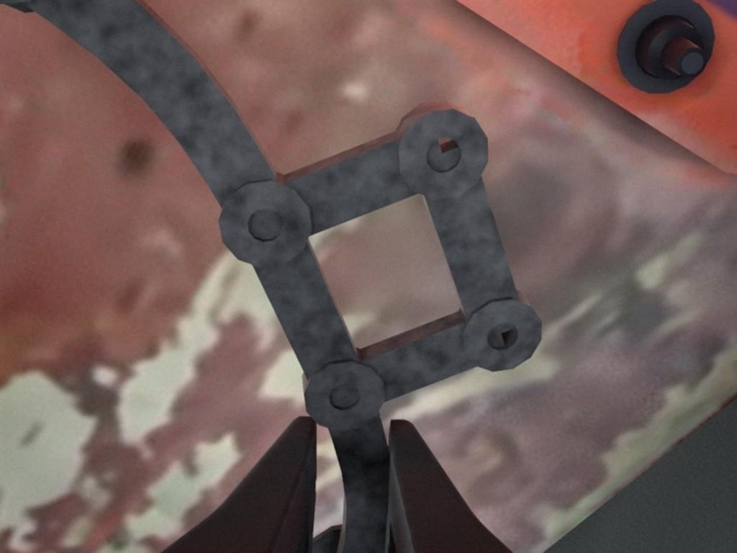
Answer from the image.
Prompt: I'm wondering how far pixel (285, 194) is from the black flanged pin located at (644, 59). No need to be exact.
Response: Approx. 0.06 m.

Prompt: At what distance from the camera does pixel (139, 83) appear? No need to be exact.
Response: Approx. 0.08 m.

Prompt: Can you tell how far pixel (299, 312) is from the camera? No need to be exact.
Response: Approx. 0.09 m.

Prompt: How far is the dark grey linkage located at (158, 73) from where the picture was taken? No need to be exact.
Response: Approx. 0.08 m.

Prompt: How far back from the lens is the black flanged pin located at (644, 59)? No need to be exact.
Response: Approx. 0.11 m.

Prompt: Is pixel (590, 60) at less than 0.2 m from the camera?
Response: Yes.

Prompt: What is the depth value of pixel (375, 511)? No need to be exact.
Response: Approx. 0.11 m.

